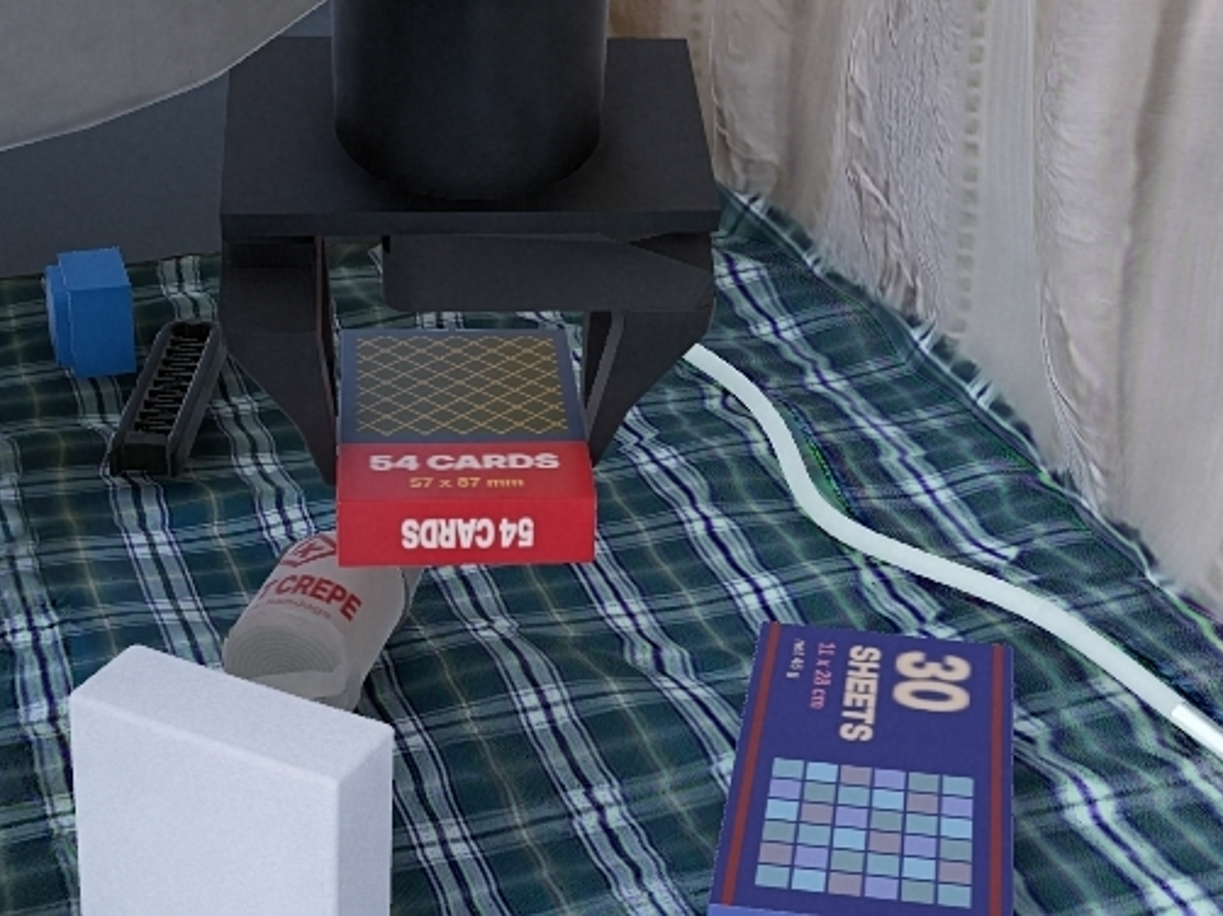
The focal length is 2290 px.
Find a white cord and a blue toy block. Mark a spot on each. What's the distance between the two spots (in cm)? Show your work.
White cord: pixel (1204, 734), depth ≈ 59.1 cm
Blue toy block: pixel (74, 317), depth ≈ 72.9 cm
Difference across the image ≈ 35.1 cm
Depth difference = 72.9 − 59.1 = 13.8 cm
Distance = √(difference across the image² + depth difference²) = √(35.1² + 13.8²) = 37.7 cm
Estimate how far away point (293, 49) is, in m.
0.508
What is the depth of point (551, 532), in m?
0.527
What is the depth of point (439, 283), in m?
0.482
